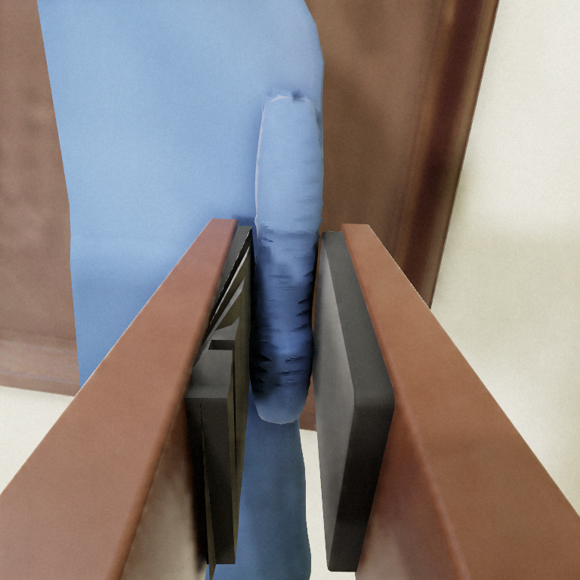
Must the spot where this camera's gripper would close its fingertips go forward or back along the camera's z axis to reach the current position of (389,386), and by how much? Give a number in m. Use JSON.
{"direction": "back", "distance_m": 0.036}

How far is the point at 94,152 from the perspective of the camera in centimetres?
7.0

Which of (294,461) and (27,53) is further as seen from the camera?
(27,53)

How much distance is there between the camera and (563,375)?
0.246m

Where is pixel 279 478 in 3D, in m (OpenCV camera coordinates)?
(-0.002, 0.036, 0.076)

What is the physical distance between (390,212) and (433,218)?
2.5 centimetres

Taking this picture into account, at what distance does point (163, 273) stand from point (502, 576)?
0.219 ft

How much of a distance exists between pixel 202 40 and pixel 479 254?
8.40 inches

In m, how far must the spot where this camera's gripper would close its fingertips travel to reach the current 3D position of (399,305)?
0.029

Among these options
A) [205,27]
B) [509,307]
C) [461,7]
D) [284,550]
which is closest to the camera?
[205,27]

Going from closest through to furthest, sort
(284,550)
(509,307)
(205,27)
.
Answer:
1. (205,27)
2. (284,550)
3. (509,307)

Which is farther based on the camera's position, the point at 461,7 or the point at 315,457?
the point at 315,457

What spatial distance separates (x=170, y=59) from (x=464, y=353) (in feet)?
0.765

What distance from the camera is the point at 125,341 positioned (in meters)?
0.033

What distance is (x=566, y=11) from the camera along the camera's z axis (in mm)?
211

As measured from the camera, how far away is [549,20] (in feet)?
0.694

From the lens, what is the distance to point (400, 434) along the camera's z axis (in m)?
0.028

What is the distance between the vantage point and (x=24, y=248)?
22.8 centimetres

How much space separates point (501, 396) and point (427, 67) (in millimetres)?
198

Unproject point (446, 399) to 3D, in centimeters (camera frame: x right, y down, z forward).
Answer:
(1.1, 0.8, 2.9)

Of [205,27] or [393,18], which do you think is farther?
[393,18]

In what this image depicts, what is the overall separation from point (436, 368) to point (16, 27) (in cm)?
27.5

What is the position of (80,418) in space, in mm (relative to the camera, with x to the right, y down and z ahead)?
(-14, 8, 26)

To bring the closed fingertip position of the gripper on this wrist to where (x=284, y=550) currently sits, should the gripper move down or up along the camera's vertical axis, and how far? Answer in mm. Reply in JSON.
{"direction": "down", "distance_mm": 51}

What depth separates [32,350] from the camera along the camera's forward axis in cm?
23.5

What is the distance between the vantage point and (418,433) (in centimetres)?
2.6

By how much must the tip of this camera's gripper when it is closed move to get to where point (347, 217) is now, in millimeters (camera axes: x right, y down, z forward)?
(33, -43, 159)
